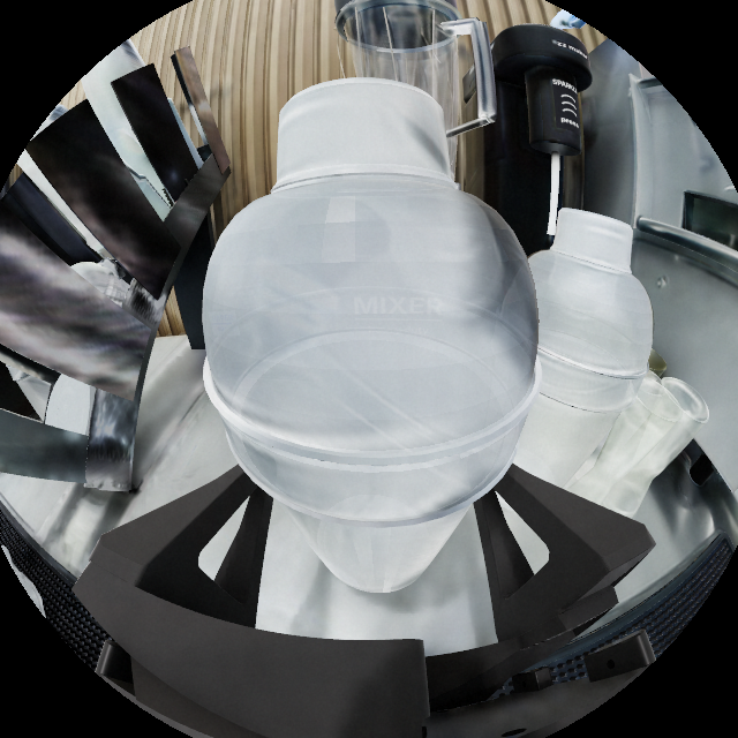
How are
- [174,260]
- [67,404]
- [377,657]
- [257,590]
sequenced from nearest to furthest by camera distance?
1. [377,657]
2. [257,590]
3. [67,404]
4. [174,260]

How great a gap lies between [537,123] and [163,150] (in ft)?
1.220

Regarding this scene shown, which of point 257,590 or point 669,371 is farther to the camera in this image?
point 669,371

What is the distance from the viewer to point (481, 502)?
0.303 feet

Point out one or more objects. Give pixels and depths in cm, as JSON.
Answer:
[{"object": "dispenser rack", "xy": [113, 211], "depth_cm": 13.8}, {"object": "clear shaker", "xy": [412, 294], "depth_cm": 3.3}]

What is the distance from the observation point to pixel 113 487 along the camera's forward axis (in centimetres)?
14.9

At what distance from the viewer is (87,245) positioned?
0.539 feet

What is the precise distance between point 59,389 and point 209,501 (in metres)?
0.266

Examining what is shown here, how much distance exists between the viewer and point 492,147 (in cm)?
21.4

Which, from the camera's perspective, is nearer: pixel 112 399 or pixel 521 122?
pixel 112 399

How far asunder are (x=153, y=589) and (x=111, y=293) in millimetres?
248

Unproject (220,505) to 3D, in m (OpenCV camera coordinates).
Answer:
(-0.041, 0.038, 0.064)

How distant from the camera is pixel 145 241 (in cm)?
18.7

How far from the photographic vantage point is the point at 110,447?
6.04 inches

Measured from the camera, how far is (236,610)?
59 mm

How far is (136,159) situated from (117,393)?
25.8cm

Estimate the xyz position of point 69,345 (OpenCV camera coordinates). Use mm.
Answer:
(-212, -17, 118)

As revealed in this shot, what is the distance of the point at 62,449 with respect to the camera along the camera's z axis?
105 millimetres
